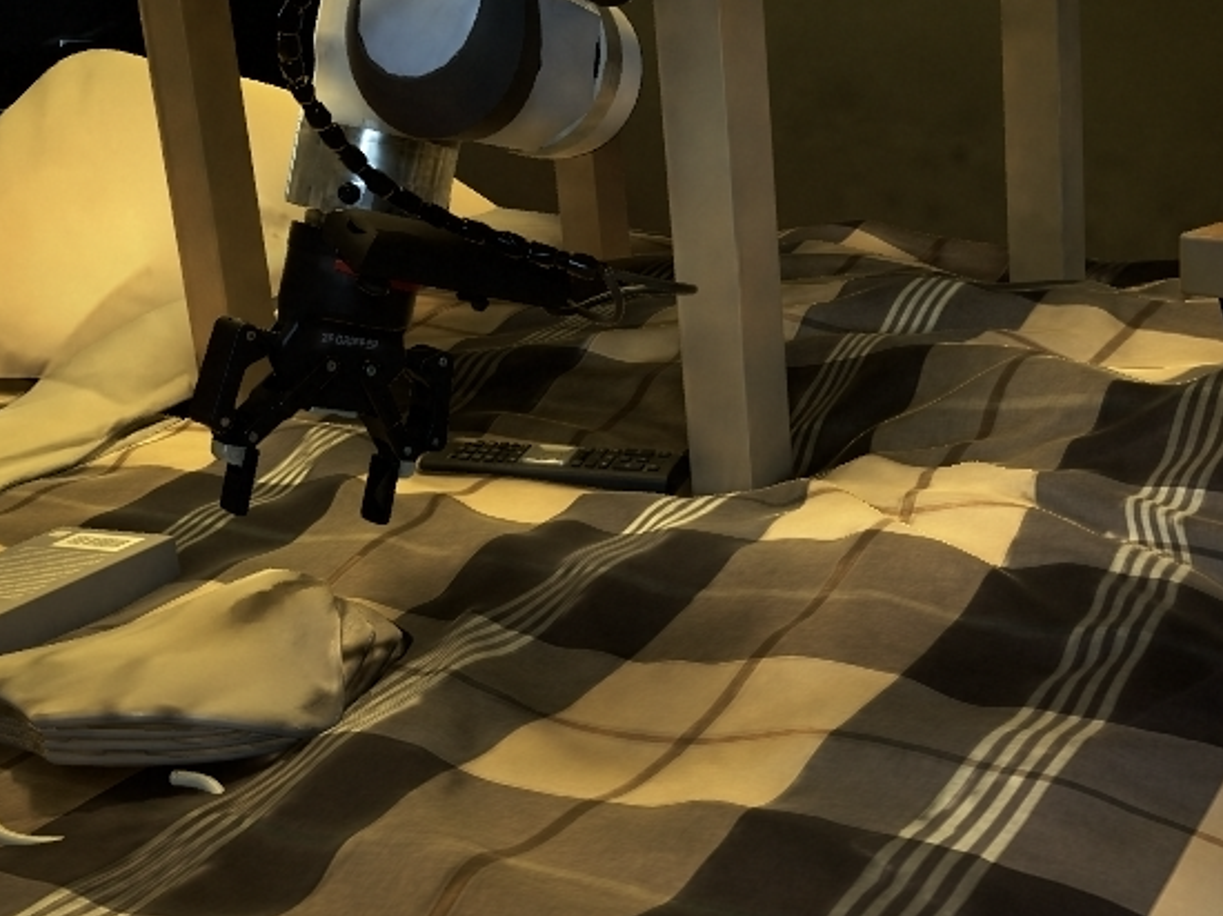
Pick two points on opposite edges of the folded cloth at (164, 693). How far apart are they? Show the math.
True span ~ 20.3 cm
Edges: (4, 744), (394, 622)
Apparent span = sqrt((394 - 4)**2 + (744 - 622)**2) = 409 px
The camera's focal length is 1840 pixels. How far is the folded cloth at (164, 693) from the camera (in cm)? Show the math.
Distance from the camera = focal length * true span / apparent span = 1840 * 20.3 / 409 = 91.3 cm
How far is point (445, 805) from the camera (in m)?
0.787
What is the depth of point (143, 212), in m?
1.633
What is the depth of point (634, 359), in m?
1.455
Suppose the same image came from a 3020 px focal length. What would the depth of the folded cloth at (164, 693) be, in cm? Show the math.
Distance from the camera = focal length * true span / apparent span = 3020 * 20.3 / 409 = 149.9 cm
